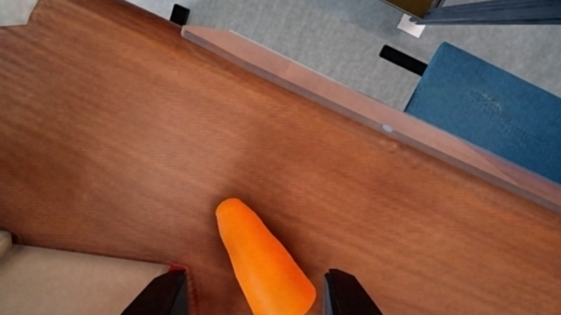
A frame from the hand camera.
Measure the straight-line distance from the point at (458,184) to the point at (106,16). [cm] A rough figure will do.
17
Estimate the camera's range to the point at (106,16). [cm] A rough figure will do.
15
Work out how far the point at (134,131) is from the camera's viewpoint. [cm] A rough figure will do.
16
depth from camera for the point at (281,269)
[cm] A rough figure will do.
16
